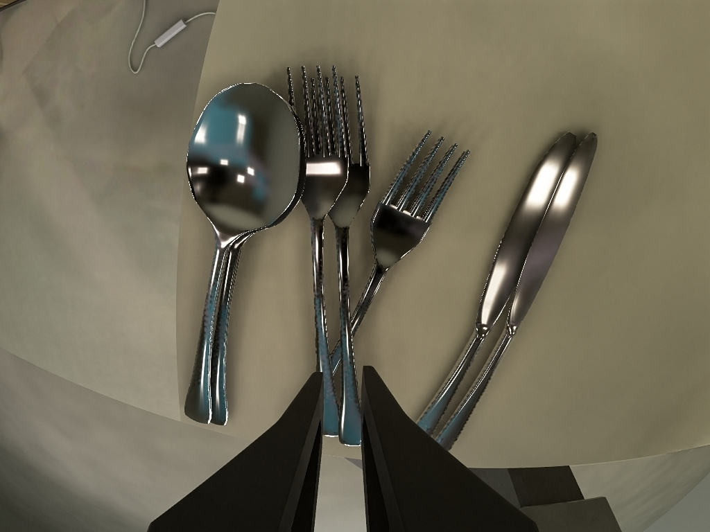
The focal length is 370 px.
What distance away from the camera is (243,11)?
4.71 inches

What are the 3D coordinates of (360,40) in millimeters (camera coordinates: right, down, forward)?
(2, -90, 127)

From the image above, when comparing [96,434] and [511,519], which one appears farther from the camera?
[96,434]

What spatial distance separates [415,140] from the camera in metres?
0.15

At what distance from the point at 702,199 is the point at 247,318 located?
284mm

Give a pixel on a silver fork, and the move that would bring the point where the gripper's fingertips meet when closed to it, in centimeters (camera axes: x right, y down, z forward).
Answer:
(340, 214), offset (-0.2, -5.9, 3.9)

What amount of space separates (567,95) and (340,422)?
0.21 meters

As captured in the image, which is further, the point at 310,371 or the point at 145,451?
the point at 145,451

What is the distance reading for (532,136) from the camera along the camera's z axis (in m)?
0.14

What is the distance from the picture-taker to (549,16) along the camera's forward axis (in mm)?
119

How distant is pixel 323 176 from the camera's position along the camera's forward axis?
14.6cm

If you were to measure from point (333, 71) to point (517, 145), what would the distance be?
3.38 inches

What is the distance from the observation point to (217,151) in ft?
0.42

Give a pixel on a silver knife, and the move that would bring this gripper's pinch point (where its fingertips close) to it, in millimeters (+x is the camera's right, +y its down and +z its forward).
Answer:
(543,258), offset (96, -41, 51)

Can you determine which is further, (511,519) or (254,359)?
(254,359)

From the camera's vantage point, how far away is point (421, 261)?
0.557ft

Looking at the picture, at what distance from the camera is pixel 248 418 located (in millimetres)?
216

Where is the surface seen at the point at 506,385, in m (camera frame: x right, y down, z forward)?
(0.095, 0.075, 0.208)

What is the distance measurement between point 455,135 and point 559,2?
8.4 cm
